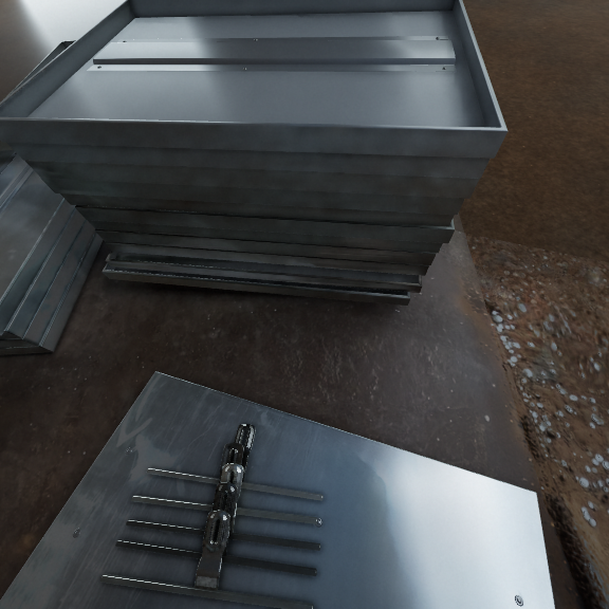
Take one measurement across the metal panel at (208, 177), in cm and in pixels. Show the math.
True span ≈ 62.1 cm
Edge pixels: (33, 170), (474, 188)
Apparent span = √((474 − 33)² + (188 − 170)²) = 441 px
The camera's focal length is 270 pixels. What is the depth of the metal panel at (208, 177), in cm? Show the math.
Distance = focal length × true span ÷ apparent span = 270 × 62.1 ÷ 441 = 38.0 cm
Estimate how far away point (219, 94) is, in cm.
38.9
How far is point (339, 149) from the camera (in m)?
0.310
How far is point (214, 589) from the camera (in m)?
0.322
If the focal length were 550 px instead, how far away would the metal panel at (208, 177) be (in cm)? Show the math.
Distance = focal length × true span ÷ apparent span = 550 × 62.1 ÷ 441 = 77.4 cm
